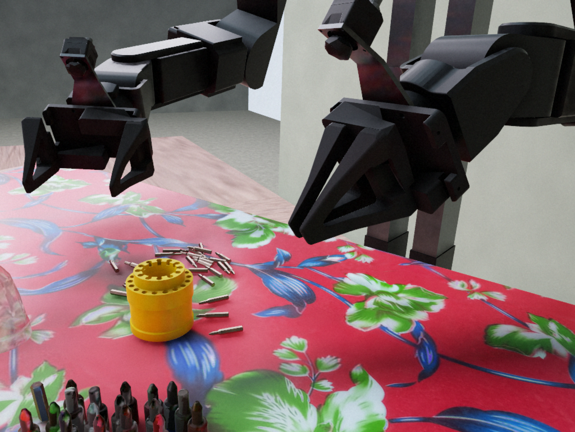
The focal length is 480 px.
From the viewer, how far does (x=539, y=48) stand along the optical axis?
348 mm

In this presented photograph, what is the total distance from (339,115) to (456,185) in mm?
95

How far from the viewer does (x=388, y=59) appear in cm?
79.5

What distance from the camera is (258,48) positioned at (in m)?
0.800

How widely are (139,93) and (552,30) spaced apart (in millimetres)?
427

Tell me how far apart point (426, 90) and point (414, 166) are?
0.173 ft

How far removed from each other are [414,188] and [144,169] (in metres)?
0.318

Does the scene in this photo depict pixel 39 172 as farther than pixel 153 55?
No

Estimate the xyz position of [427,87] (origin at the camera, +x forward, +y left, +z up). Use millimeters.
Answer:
(315, -92, 85)

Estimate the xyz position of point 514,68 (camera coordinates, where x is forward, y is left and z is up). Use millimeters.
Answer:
(325, -154, 100)

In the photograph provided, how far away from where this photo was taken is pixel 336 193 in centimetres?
30.4

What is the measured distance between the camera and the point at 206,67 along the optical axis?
72.9cm

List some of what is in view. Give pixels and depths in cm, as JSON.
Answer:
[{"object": "yellow tiered screwdriver bit holder", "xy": [159, 291], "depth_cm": 35.1}]

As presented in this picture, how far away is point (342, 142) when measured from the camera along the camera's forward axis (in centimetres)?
32.5

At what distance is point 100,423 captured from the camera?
25.1 cm

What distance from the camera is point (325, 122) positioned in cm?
34.8

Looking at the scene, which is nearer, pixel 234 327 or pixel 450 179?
pixel 450 179

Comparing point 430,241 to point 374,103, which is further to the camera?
point 430,241
